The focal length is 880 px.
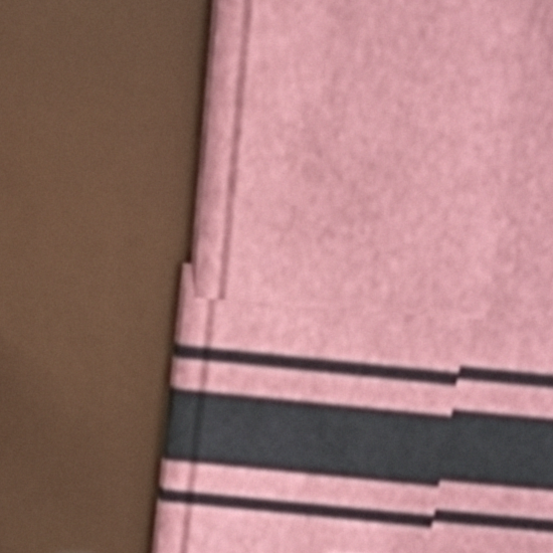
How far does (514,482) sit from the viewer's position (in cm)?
23.0

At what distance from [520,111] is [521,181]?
16mm

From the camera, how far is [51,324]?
0.700 ft

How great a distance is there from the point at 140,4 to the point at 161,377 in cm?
9.0

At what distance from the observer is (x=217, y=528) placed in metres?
0.222

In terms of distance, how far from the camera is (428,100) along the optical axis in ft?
0.693

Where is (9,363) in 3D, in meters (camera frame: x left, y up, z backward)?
(0.067, -0.022, -0.214)

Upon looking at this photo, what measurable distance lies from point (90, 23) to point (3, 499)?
12.1cm

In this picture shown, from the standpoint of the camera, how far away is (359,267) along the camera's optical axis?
0.216 meters

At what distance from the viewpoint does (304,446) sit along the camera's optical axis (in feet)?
0.726

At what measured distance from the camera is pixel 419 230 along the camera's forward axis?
21.6 centimetres

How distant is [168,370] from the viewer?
0.219 meters

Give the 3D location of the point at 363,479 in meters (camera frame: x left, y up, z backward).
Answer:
(-0.021, -0.051, -0.225)

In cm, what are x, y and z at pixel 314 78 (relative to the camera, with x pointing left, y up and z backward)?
(-0.8, 4.5, -20.7)

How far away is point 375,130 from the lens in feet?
0.691

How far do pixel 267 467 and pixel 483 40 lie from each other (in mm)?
113
